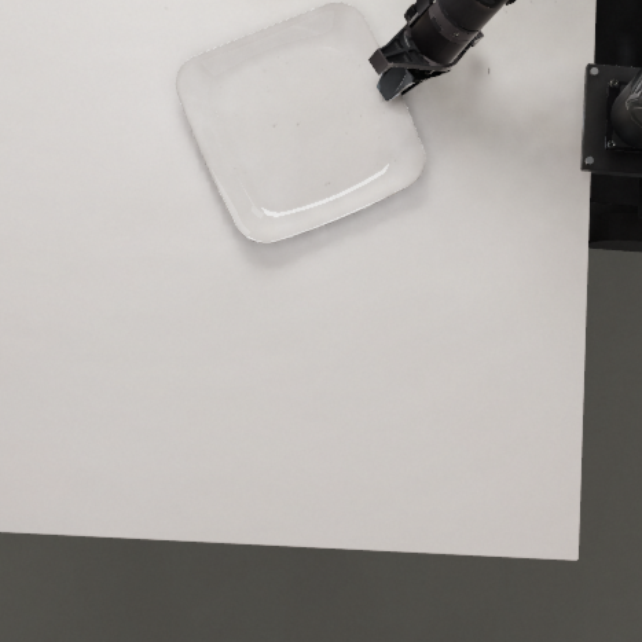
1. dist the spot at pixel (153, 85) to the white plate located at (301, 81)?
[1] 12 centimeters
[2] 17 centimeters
2
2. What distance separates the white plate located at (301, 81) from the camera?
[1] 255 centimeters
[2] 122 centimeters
2
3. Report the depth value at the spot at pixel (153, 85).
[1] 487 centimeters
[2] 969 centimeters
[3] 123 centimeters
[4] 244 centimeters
3
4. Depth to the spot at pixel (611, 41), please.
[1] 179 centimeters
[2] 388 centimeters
1
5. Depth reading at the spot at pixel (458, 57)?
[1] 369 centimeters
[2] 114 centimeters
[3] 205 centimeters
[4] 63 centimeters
2
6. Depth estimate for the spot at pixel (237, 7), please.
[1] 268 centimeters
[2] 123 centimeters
2
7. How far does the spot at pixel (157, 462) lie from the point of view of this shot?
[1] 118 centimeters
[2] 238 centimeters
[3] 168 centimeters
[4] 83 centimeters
1
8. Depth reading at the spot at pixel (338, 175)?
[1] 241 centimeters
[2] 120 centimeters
2
